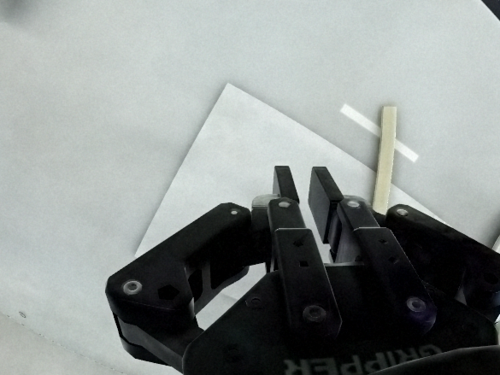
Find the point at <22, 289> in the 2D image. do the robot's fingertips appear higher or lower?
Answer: The robot's fingertips are higher in the 2D image.
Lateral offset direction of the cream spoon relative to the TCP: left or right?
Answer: I'm going with right.
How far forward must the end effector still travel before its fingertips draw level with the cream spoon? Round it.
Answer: It's 7 cm.
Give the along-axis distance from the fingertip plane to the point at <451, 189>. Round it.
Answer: About 8 cm, forward only.
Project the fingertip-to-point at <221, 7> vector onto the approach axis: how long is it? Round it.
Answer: 8 cm more.
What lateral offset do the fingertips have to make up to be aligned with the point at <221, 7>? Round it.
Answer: 4 cm left to line up with the point at <221, 7>.
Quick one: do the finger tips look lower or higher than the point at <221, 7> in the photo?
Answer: In the photo, the finger tips appear lower than the point at <221, 7>.
